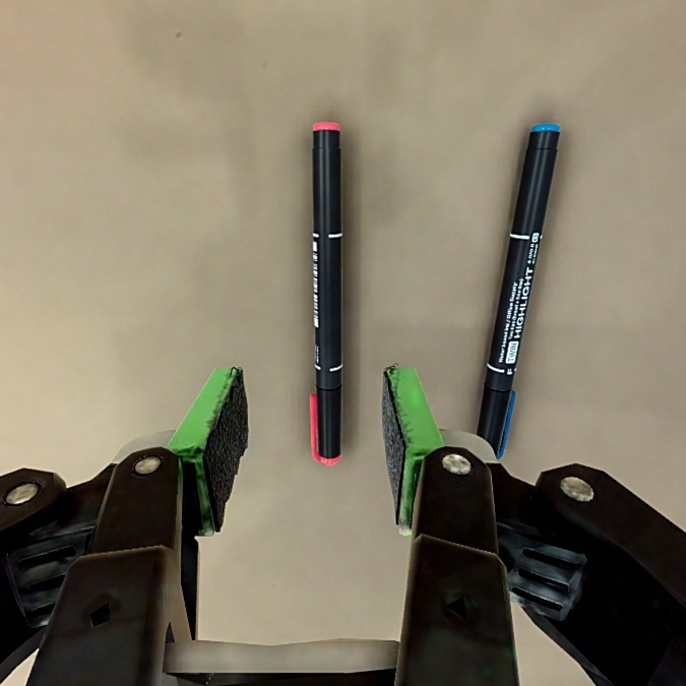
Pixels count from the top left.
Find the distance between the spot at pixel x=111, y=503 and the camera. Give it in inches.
2.5 in.
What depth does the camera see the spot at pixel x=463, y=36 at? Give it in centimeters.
12.5 cm.
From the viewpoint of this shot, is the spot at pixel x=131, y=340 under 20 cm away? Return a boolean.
True
